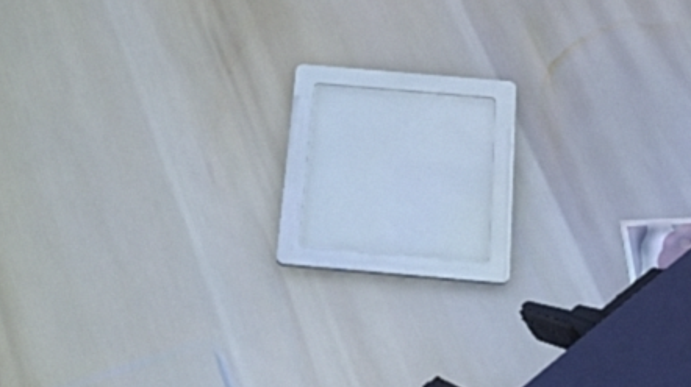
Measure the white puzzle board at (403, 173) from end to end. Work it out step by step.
Real span ≈ 11.0 cm
Opposite edges: (286, 164), (512, 183)
Span in the image = √((512 − 286)² + (183 − 164)²) = 227 px
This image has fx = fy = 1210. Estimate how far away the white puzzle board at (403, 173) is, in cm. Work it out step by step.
Distance = focal length × real span / span in the image = 1210 × 11.0 / 227 = 58.6 cm
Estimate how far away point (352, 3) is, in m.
0.62
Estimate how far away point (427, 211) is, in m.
0.58
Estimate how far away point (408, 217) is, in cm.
57.8
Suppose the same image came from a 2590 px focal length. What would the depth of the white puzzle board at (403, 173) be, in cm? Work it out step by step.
Distance = focal length × real span / span in the image = 2590 × 11.0 / 227 = 125.5 cm
